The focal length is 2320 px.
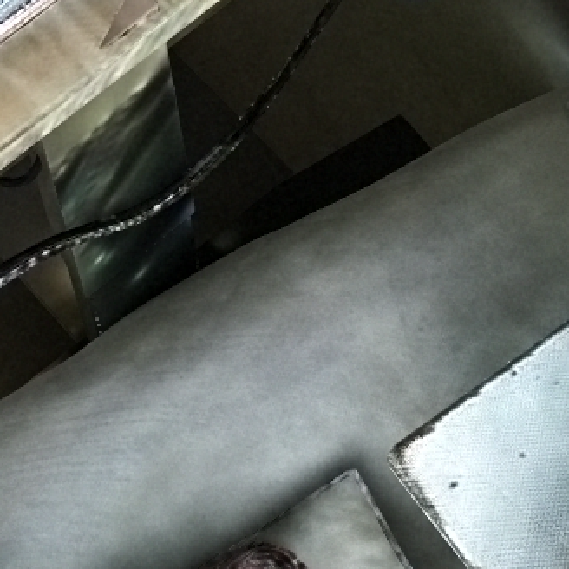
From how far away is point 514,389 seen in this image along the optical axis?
1619 mm

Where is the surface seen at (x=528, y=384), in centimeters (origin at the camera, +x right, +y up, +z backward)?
(16.8, -6.8, -161.8)

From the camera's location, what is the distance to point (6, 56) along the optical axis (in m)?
1.67

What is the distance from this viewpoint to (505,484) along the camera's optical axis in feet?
5.22

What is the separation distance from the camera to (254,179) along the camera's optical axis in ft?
7.46

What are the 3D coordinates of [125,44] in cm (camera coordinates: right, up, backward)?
(-11.5, 17.4, -166.9)

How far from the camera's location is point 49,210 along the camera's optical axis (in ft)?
6.20

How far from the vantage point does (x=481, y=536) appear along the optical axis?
5.190 feet

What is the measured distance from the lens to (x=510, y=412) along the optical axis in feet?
5.29

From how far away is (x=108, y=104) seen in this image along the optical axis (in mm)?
1730

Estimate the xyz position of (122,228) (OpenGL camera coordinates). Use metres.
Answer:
(-0.130, 0.045, -1.858)

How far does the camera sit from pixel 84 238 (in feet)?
6.03
